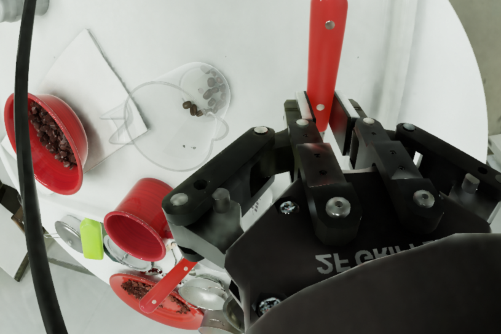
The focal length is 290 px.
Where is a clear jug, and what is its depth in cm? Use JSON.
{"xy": [168, 142], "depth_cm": 26.3}
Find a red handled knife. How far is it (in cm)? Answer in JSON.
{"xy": [321, 13], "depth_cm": 12.0}
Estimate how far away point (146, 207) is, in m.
0.32
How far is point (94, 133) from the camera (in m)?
0.35
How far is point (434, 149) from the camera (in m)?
0.11
